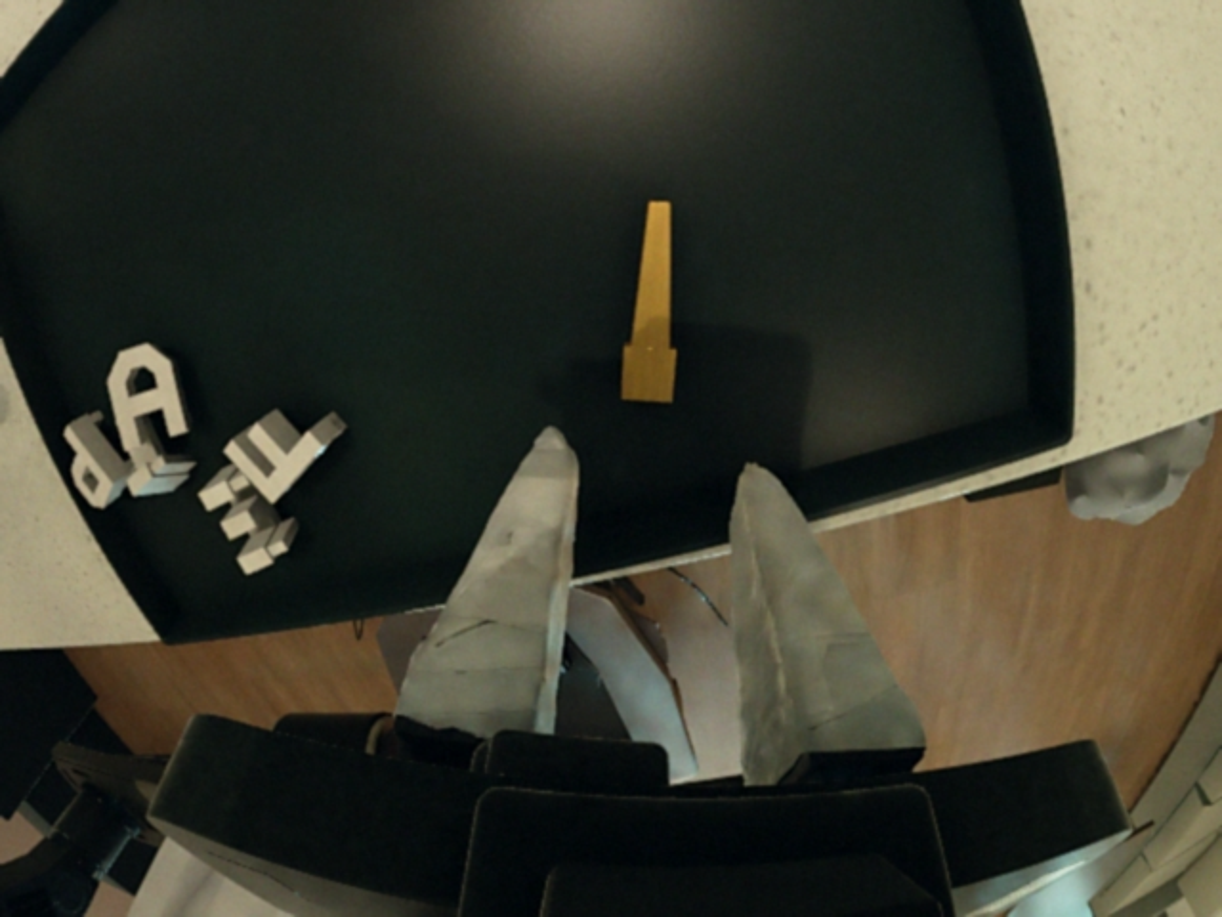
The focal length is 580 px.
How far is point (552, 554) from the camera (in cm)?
8.3
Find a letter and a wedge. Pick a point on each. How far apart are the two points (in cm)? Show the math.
Letter: pixel (132, 405), depth ≈ 13.7 cm
Wedge: pixel (655, 356), depth ≈ 14.3 cm
Gap across the image ≈ 15.9 cm
Depth gap = 14.3 - 13.7 = 0.6 cm
Distance = √(gap across the image² + depth gap²) = √(15.9² + 0.6²) = 15.9 cm
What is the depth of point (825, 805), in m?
0.04
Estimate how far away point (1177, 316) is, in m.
0.13
